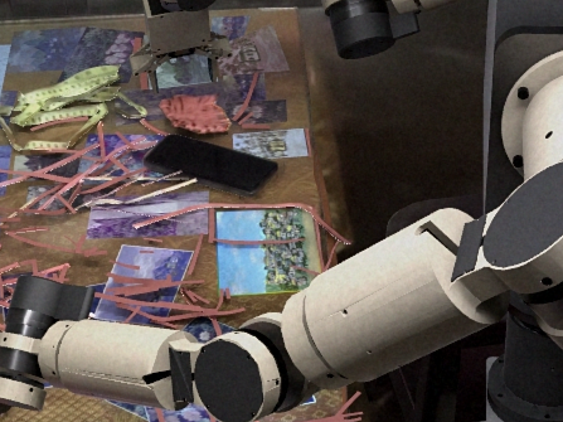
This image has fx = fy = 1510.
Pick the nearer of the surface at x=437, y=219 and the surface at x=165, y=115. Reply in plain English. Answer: Weighing the surface at x=437, y=219 against the surface at x=165, y=115 for camera distance, the nearer is the surface at x=437, y=219.
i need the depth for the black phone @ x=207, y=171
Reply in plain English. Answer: The black phone @ x=207, y=171 sits 2.04 meters from the camera.
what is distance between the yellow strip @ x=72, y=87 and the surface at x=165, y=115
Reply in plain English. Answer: The Euclidean distance from the yellow strip @ x=72, y=87 to the surface at x=165, y=115 measures 0.17 meters.
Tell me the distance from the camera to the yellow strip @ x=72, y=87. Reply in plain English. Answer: The z-distance from the camera to the yellow strip @ x=72, y=87 is 2.24 meters.
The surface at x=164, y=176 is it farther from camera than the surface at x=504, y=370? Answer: Yes
